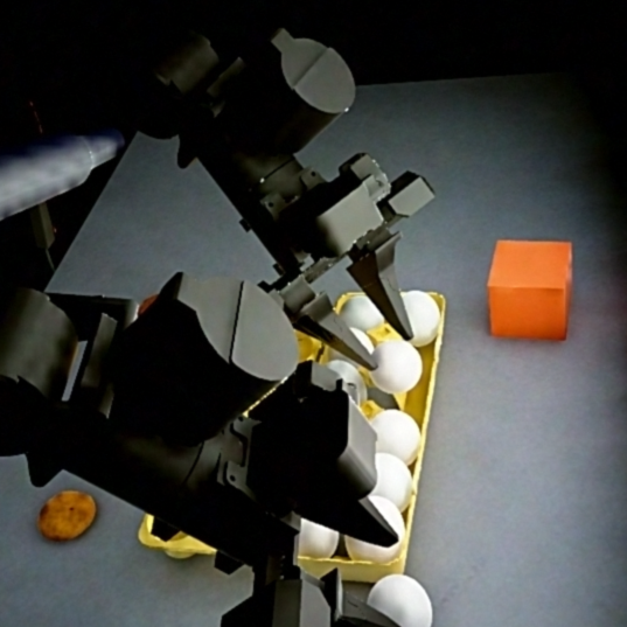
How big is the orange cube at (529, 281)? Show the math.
True size: about 8.0 cm
Edge pixels: (528, 338), (531, 241)
Apparent size = sqrt((531 - 528)^2 + (338 - 241)^2) = 97 px
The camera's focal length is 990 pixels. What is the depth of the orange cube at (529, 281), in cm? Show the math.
Distance from the camera = focal length * true size / apparent size = 990 * 8.0 / 97 = 81.6 cm
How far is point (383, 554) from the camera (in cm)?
65.1
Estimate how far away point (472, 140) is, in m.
1.066
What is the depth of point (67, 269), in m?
1.024
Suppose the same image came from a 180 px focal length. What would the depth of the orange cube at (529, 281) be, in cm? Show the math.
Distance from the camera = focal length * true size / apparent size = 180 * 8.0 / 97 = 14.8 cm
